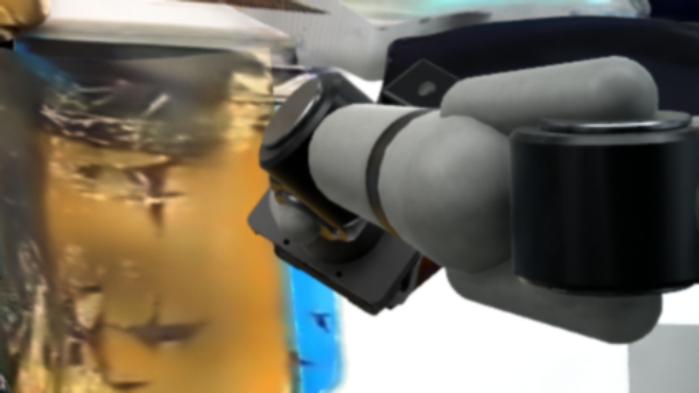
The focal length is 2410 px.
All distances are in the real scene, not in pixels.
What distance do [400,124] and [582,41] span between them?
683 millimetres

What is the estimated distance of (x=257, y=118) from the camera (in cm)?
176.2

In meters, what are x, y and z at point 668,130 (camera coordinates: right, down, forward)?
(0.128, -0.027, 0.967)

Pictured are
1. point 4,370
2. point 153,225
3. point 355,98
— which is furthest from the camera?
point 153,225

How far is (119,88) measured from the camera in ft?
5.889

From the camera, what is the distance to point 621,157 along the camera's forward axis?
3.114ft

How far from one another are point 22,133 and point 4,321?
195 mm

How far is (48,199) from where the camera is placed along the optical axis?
66.85 inches

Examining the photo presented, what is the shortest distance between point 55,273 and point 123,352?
0.085m

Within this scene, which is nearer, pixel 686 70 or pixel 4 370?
pixel 4 370

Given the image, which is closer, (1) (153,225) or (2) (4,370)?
(2) (4,370)

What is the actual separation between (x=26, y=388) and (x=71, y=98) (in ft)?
0.984

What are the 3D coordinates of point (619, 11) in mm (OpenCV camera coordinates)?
(204, -140, 1818)

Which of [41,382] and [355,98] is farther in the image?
[41,382]

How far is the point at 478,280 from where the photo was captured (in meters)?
1.035

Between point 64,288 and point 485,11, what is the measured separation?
0.389 meters

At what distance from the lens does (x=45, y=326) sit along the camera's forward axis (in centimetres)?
160.2

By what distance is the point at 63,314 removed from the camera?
1617mm

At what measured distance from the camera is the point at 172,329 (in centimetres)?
161.8

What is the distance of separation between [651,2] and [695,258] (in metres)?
0.985

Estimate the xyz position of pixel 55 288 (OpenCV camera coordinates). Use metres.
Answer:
(-0.200, 0.062, 1.633)

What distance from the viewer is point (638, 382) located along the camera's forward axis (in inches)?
63.17

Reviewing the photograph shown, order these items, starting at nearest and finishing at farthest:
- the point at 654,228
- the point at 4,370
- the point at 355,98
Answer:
the point at 654,228 < the point at 355,98 < the point at 4,370
